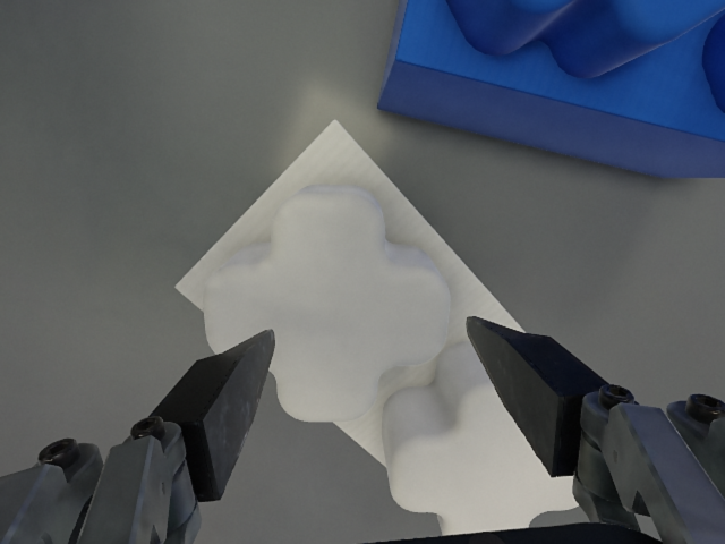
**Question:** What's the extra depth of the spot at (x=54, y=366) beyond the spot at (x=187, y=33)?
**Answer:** 0.088 meters

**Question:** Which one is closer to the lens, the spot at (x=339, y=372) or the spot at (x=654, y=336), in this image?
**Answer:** The spot at (x=339, y=372)

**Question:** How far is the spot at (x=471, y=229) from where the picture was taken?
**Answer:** 0.378 meters

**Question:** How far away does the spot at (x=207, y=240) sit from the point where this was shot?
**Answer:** 0.375 meters

